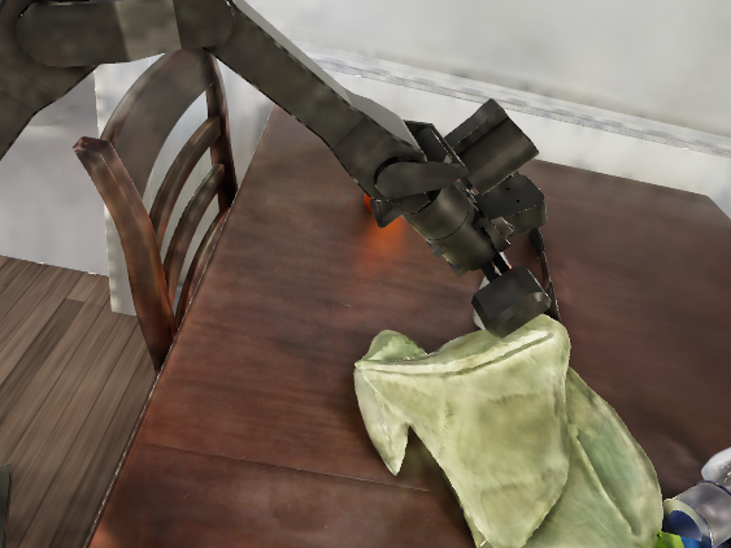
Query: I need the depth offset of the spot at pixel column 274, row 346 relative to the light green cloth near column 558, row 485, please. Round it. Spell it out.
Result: nine centimetres
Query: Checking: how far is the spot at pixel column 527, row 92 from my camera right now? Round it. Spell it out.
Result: one hundred three centimetres
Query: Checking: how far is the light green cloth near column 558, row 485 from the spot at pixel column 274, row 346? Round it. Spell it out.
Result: thirty-one centimetres
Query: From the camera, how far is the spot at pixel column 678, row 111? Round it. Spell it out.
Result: one hundred five centimetres
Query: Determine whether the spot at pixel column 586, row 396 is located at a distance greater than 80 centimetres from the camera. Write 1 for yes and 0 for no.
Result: 0
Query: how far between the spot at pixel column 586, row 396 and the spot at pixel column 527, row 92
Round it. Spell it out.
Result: sixty-eight centimetres
